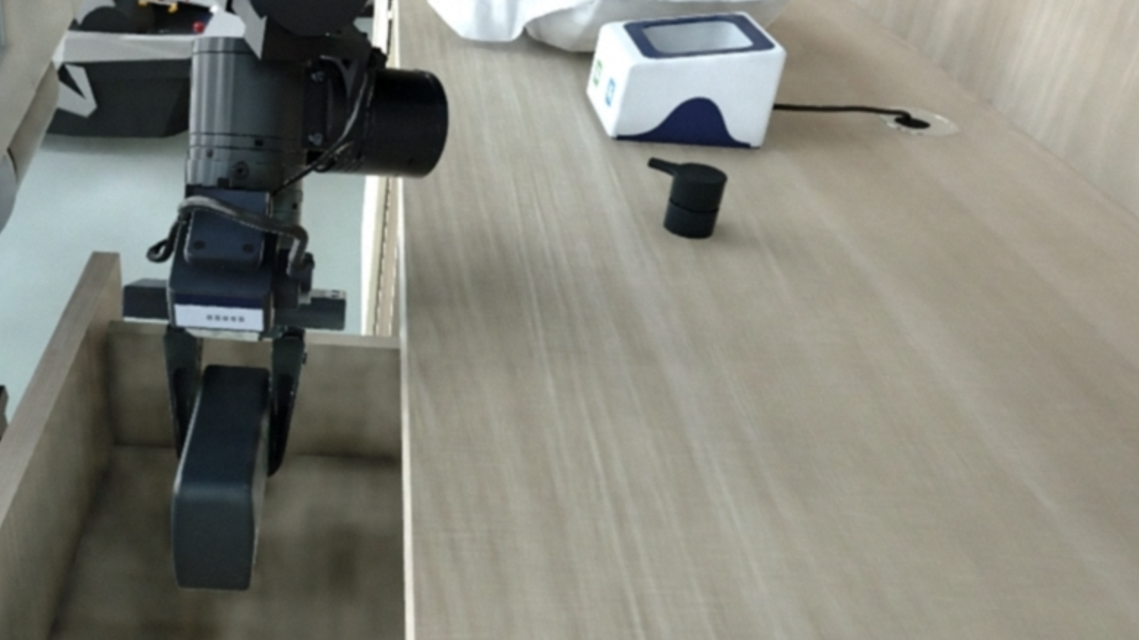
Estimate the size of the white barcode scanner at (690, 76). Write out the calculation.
True size ≈ 13.6 cm
Edges: (591, 70), (778, 82)
Size in the image = √((778 - 591)² + (82 - 70)²) = 187 px
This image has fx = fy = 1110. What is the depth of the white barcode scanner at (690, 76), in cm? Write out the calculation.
Depth = focal length · true size / size in the image = 1110 · 13.6 / 187 = 80.7 cm
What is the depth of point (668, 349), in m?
0.538
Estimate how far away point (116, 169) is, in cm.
242.2
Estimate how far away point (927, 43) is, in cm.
101.8
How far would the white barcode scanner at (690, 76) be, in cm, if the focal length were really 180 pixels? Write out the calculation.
Depth = focal length · true size / size in the image = 180 · 13.6 / 187 = 13.1 cm
